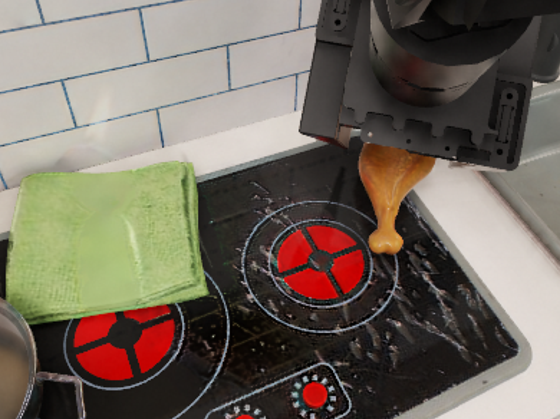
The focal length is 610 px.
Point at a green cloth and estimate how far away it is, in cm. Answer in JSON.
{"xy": [109, 247], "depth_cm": 34.1}
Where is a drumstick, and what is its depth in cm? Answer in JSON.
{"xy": [386, 187], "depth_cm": 36.8}
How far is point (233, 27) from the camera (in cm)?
37.4
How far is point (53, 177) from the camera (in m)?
0.375
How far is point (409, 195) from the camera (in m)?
0.398
